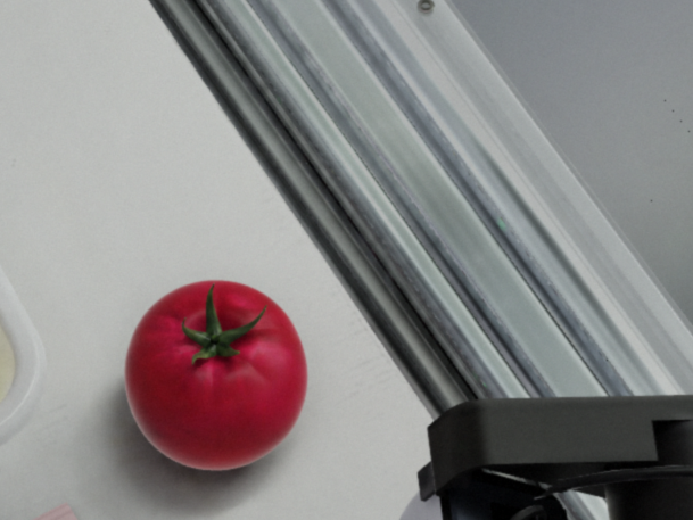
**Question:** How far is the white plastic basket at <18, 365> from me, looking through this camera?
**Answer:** 196 cm

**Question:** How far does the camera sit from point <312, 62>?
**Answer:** 217 cm

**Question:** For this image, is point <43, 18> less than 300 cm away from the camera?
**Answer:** yes

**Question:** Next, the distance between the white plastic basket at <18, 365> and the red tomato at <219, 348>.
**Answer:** 10 cm

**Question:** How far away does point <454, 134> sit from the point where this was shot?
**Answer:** 215 cm

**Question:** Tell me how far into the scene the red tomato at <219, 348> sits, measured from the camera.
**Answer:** 202 cm

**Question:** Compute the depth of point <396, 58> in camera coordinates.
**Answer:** 217 cm

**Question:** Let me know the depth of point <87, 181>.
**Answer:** 214 cm

